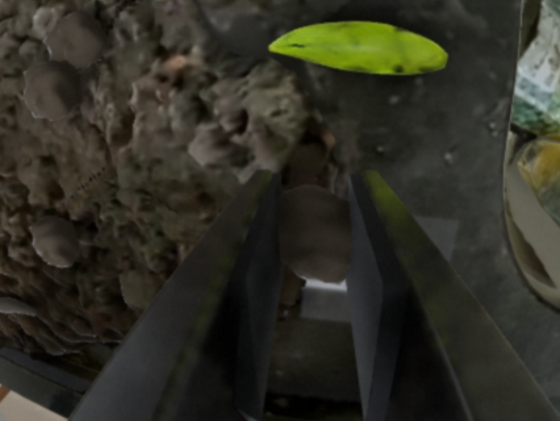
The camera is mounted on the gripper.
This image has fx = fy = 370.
Relative to the camera, the spot at pixel [303, 399] sits at a depth of 17.6 cm.
The spot at pixel [84, 158] has a depth from the camera of 13.4 cm.
The estimated distance from the spot at pixel [88, 104] to the spot at pixel [118, 109] is 1.5 cm.
The spot at pixel [118, 53] appears at a camera distance of 11.9 cm.
The camera sees the spot at pixel [121, 111] at a depth of 12.7 cm.
The actual distance between the spot at pixel [303, 399] and the spot at pixel [84, 158] is close to 15.5 cm.
Looking through the camera, the spot at pixel [243, 75] is about 12.0 cm away.
The camera depth at the spot at pixel [118, 109] is 12.6 cm.
